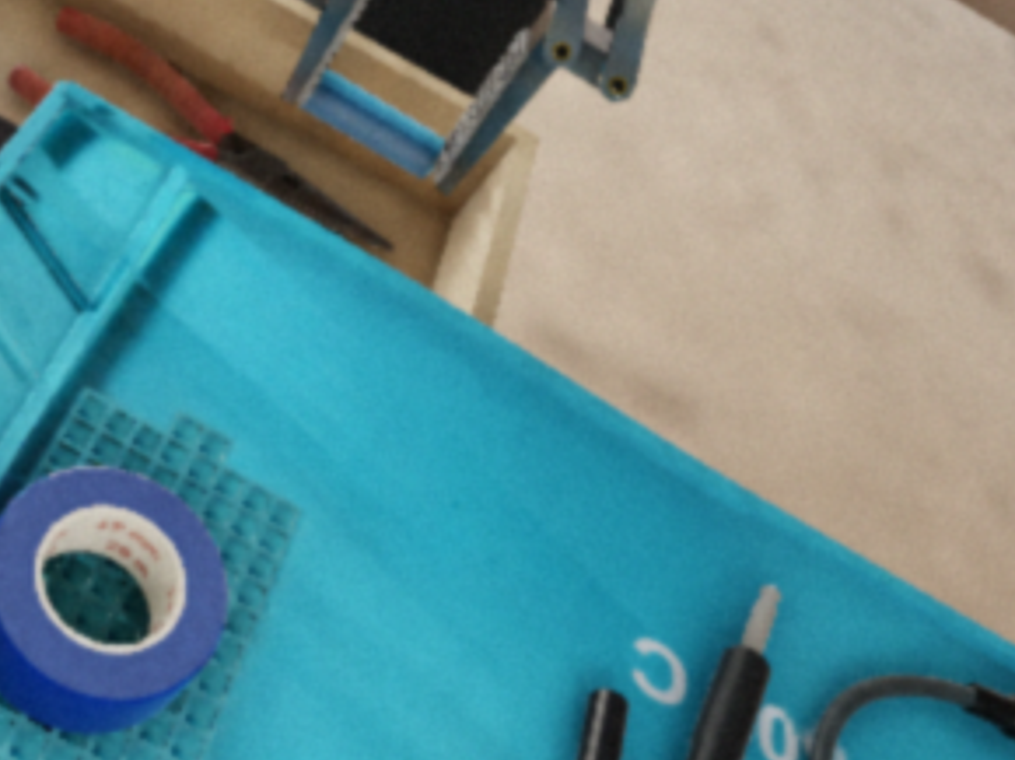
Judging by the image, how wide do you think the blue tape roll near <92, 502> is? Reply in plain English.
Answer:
The blue tape roll near <92, 502> has a width of 5.7 centimetres.
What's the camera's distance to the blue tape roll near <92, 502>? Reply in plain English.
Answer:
Looking through the camera, the blue tape roll near <92, 502> is about 30.4 centimetres away.
